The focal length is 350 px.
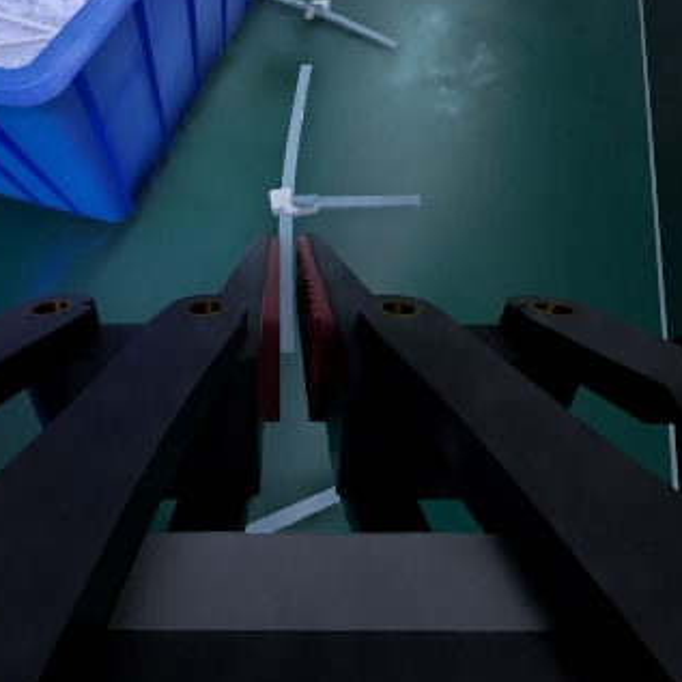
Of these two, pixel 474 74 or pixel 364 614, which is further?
pixel 474 74

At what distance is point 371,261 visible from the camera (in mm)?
176

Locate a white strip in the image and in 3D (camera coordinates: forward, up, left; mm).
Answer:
[282, 205], at (131, 53, 26)

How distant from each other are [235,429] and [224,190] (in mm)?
170

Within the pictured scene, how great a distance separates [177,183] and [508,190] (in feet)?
0.59

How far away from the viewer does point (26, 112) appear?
0.314 feet

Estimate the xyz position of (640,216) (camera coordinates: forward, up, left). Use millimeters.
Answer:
(216, 66, -147)

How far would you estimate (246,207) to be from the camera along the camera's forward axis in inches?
6.88

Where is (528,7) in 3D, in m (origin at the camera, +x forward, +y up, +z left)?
(0.280, 0.245, -0.126)

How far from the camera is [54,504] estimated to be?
1.6 cm

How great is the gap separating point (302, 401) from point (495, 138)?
193mm

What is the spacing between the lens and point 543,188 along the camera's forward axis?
21.3cm

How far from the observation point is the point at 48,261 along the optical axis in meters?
0.14

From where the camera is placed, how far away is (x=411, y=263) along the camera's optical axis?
0.590 ft

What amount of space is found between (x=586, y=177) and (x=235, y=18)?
0.24 metres

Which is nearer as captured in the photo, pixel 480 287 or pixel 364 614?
pixel 364 614

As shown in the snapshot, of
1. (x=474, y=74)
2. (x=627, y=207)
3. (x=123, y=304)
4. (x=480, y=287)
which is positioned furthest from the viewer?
(x=474, y=74)

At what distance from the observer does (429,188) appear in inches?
7.87
